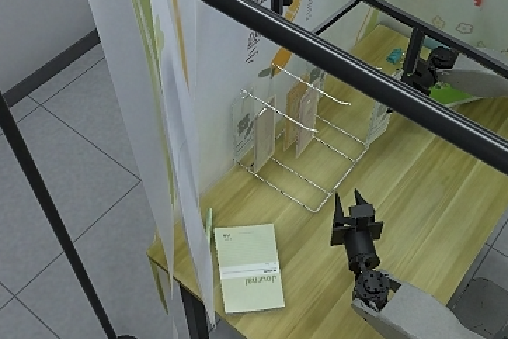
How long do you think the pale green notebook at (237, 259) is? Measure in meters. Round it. Probably 0.2 metres.
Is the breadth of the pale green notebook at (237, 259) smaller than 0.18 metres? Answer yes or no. yes
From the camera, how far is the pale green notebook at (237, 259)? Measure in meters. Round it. Estimated at 1.4 metres.
